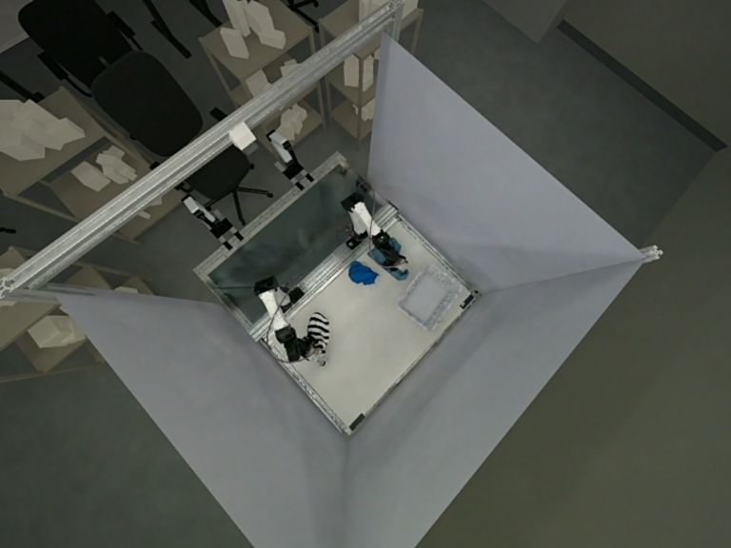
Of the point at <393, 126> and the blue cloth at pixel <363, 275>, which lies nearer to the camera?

Looks like the point at <393, 126>.

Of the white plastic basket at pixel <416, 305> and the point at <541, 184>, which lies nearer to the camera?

Looks like the point at <541, 184>.

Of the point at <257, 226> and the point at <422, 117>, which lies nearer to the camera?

Looks like the point at <422, 117>.

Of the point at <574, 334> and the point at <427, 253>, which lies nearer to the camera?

Looks like the point at <574, 334>.

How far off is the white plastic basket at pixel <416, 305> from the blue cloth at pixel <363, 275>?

Somewhere around 39.8 cm.

